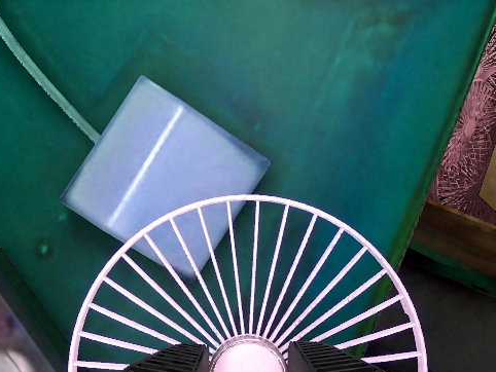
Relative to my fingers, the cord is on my left.
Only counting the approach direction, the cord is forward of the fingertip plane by 7.4 centimetres.
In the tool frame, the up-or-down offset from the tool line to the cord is 12.6 centimetres up.
